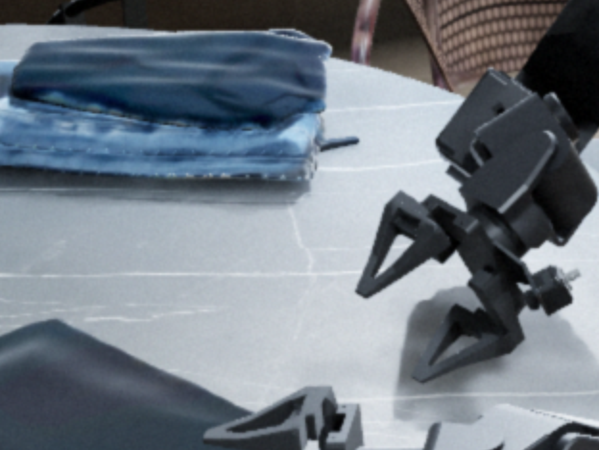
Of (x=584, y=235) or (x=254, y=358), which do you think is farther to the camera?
(x=584, y=235)

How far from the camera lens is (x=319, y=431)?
2265 millimetres

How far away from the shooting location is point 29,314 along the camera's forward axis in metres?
2.947

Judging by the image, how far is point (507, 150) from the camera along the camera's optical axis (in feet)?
8.718

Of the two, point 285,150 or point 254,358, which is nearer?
point 254,358

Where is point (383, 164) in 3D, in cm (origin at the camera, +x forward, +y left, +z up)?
(323.6, -7.9, 5.7)

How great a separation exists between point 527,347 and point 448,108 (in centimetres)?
53.3

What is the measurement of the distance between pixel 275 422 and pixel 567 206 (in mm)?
456

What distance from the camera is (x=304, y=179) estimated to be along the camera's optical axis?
10.433ft

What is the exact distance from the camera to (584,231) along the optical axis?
10.136 feet

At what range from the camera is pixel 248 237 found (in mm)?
3088

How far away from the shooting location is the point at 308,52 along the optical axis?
3.330m

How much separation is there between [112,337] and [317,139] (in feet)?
1.436

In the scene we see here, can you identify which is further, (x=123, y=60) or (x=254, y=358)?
(x=123, y=60)

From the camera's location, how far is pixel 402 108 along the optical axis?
3.362m

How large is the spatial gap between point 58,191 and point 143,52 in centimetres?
19.6

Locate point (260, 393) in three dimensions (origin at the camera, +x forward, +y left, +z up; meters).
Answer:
(2.805, 0.032, -0.138)
